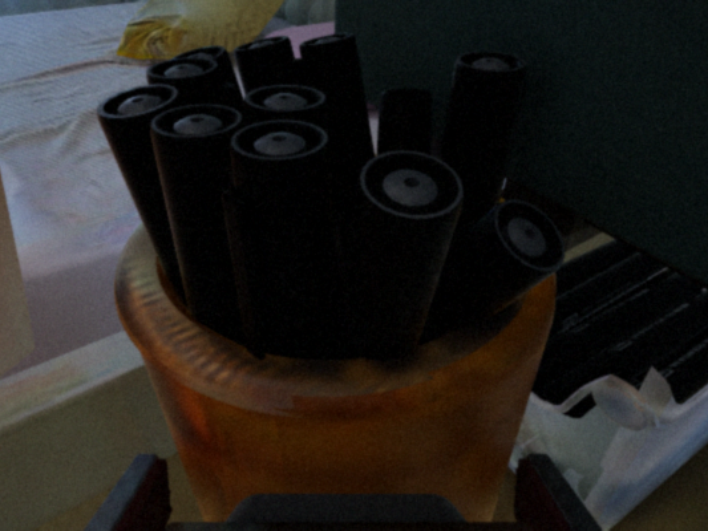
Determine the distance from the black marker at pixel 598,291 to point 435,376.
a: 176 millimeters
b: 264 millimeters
a
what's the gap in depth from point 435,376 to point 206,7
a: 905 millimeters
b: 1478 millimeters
b
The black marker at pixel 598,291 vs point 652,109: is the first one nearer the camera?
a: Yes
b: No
b
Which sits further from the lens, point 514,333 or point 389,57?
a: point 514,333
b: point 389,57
b
